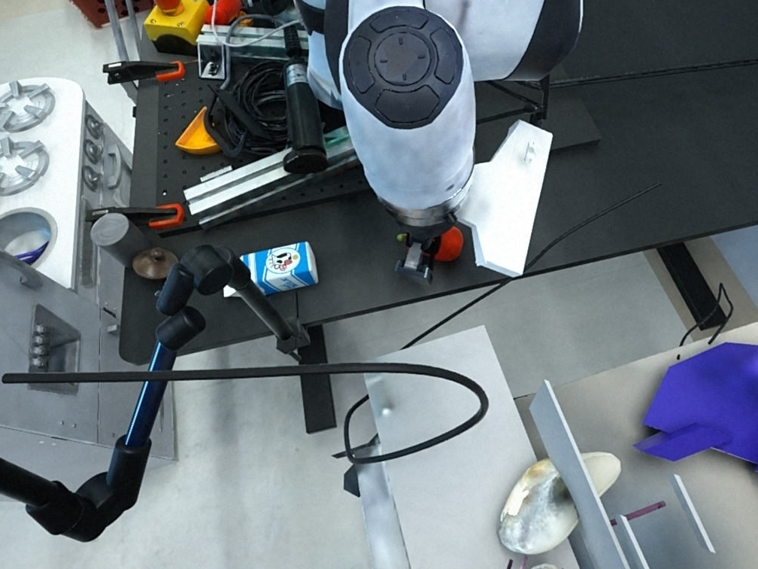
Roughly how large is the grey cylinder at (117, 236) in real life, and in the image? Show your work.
True span: about 5.8 cm
Opposite edges: (99, 219), (136, 255)
Span in the image = sqrt((136 - 99)^2 + (255 - 219)^2) = 52 px
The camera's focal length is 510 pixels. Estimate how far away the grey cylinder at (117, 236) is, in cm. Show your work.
Distance = focal length * true span / span in the image = 510 * 5.8 / 52 = 56.9 cm
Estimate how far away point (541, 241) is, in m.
0.645
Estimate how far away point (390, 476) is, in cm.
38.1
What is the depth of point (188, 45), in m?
0.806
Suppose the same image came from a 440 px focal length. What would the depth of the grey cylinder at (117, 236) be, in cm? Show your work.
Distance = focal length * true span / span in the image = 440 * 5.8 / 52 = 49.1 cm
